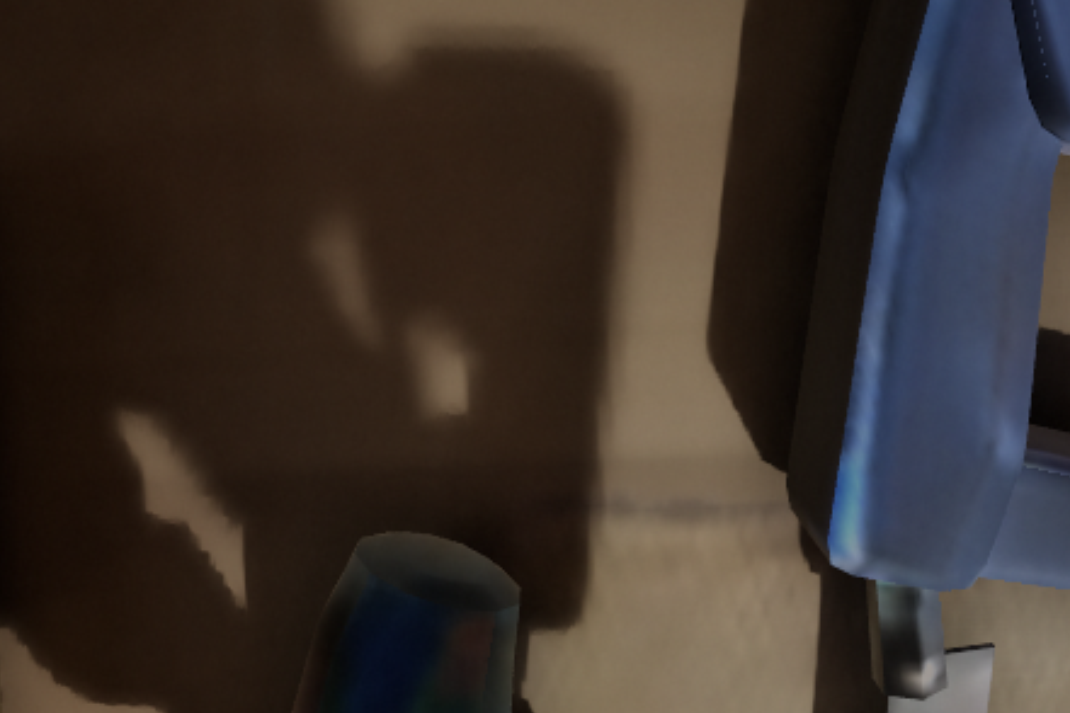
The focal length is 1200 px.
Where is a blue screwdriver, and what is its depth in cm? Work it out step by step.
Location: (389, 670)
Edge pixels: (296, 698), (511, 703)
Apparent size = √((511 - 296)² + (703 - 698)²) = 215 px
Physical size ≈ 2.4 cm
Distance from the camera = focal length · physical size / apparent size = 1200 · 2.4 / 215 = 13.4 cm
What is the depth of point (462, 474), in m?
0.15
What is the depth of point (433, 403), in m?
0.15
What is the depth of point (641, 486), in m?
0.15
